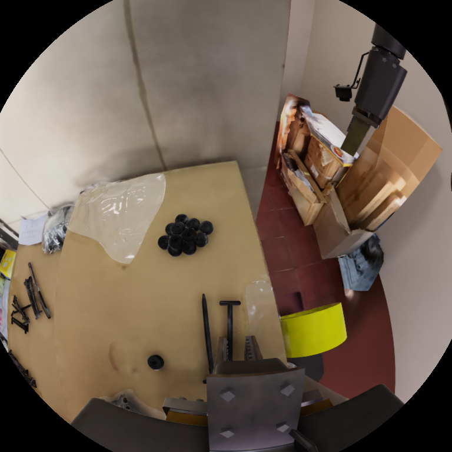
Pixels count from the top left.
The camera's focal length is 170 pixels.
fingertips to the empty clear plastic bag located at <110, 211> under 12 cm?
No.

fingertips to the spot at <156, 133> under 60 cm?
Yes.

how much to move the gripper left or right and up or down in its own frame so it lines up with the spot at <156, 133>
9.9 cm left; 21.5 cm up.

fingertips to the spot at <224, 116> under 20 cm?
No.

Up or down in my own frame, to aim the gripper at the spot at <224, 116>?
Up.

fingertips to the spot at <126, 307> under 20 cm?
Yes.

